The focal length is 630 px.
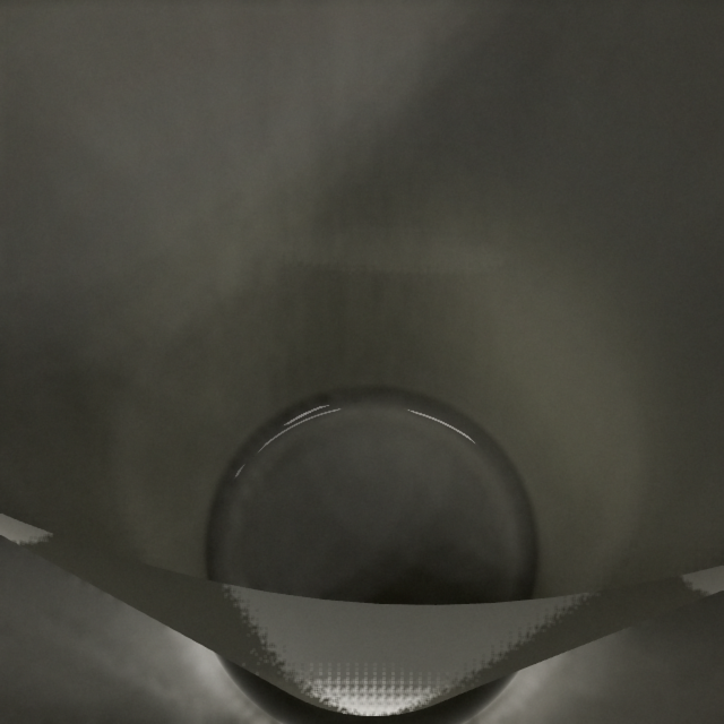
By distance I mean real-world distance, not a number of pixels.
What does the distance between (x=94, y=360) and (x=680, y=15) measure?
0.243ft

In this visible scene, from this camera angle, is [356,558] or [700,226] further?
[356,558]

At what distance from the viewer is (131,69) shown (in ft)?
0.228

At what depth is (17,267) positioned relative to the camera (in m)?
0.062

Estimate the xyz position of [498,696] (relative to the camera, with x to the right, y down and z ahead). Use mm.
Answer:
(24, 58, 110)

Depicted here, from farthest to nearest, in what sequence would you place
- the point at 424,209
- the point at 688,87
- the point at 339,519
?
1. the point at 339,519
2. the point at 424,209
3. the point at 688,87

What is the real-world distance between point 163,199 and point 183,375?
0.030m

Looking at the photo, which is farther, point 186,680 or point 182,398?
point 182,398

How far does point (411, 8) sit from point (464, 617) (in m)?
0.076

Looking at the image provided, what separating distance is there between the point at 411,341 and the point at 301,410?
0.097 ft

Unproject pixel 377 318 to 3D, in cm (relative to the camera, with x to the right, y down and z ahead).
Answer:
(0.3, -0.8, 11.9)

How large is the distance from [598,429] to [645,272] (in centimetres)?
2.6

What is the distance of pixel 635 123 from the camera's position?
0.072m

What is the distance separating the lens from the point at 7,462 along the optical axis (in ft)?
0.158

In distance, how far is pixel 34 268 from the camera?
0.212 feet

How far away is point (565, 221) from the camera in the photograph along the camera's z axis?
87mm

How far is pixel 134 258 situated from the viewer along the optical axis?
81mm

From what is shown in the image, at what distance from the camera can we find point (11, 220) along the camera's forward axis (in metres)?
0.061

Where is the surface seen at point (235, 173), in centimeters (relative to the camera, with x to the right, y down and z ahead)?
(-1.7, -2.6, 8.7)

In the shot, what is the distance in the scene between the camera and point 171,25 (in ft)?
0.229

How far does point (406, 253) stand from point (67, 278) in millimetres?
55

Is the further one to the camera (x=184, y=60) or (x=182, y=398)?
(x=182, y=398)

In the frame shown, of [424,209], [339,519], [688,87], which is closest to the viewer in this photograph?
[688,87]
